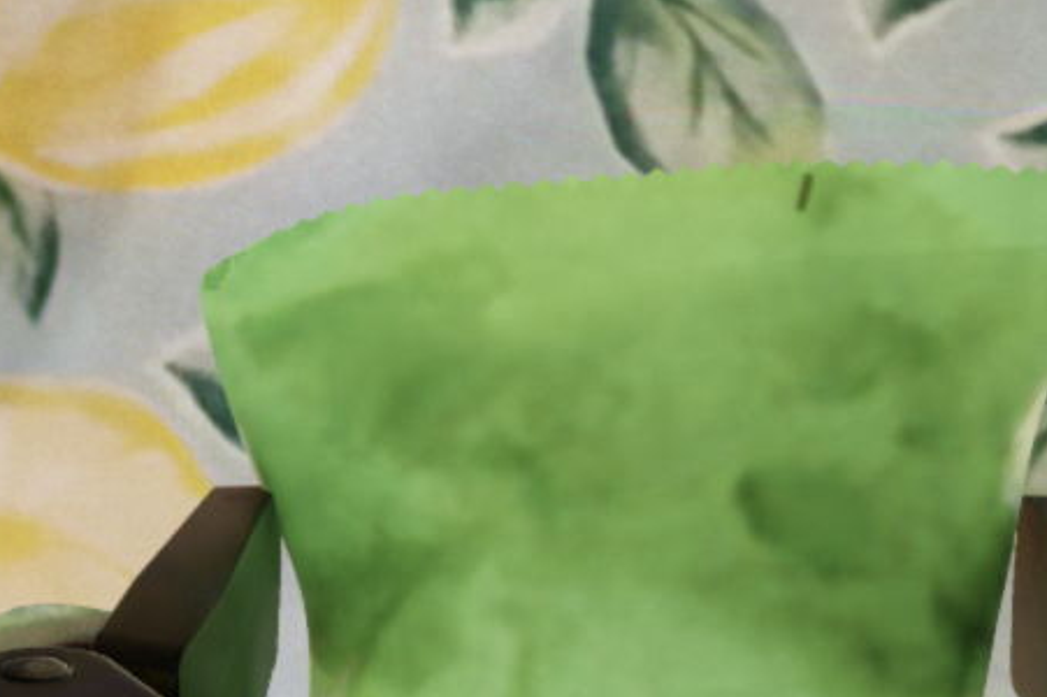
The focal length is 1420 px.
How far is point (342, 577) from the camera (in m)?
0.148
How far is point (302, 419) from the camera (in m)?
0.142
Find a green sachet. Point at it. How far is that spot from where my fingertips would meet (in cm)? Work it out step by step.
Where the fingertips would meet: at (645, 545), depth ≈ 16.2 cm
Green sachet: at (446, 444), depth ≈ 13.7 cm
Forward = object depth - fingertip depth = 13.7 - 16.2 = -2.5 cm
Right of the fingertips ≈ -2.1 cm
Down from the fingertips ≈ -1.6 cm
Total distance = √(forward² + right² + down²) = √((-2.5)² + (-2.1)² + (-1.6)²) = 3.6 cm
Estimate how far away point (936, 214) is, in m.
0.143
